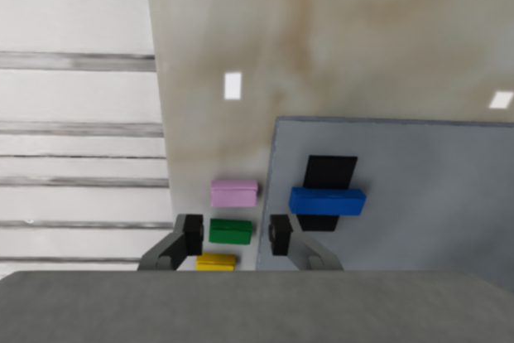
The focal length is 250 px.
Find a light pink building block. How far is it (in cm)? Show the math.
Pixel: (244, 189)
Edge pixels: (211, 193), (257, 193)
Size in the image = 257 - 211 = 46 px
Real size ≈ 3.1 cm
Depth = focal length * real size / size in the image = 250 * 3.1 / 46 = 16.8 cm
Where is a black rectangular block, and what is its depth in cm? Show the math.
Pixel: (316, 168)
Edge pixels: (305, 171), (353, 173)
Size in the image = sqrt((353 - 305)^2 + (173 - 171)^2) = 48 px
Real size ≈ 3.2 cm
Depth = focal length * real size / size in the image = 250 * 3.2 / 48 = 16.7 cm
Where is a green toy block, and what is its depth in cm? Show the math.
Pixel: (219, 234)
Edge pixels: (209, 230), (251, 233)
Size in the image = sqrt((251 - 209)^2 + (233 - 230)^2) = 42 px
Real size ≈ 3.1 cm
Depth = focal length * real size / size in the image = 250 * 3.1 / 42 = 18.5 cm
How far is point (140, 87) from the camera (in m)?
0.146
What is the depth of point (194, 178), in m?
0.175
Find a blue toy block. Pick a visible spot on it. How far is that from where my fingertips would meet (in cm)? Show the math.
Where the fingertips would meet: pixel (236, 221), depth ≈ 15.1 cm
Blue toy block: pixel (317, 200), depth ≈ 16.4 cm
Ahead = object depth - fingertip depth = 16.4 - 15.1 = 1.3 cm
Right of the fingertips ≈ 5.4 cm
Down from the fingertips ≈ -1.1 cm
Total distance = sqrt(ahead^2 + right^2 + down^2) = sqrt(1.3^2 + 5.4^2 + (-1.1)^2) = 5.7 cm
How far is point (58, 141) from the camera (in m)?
0.161
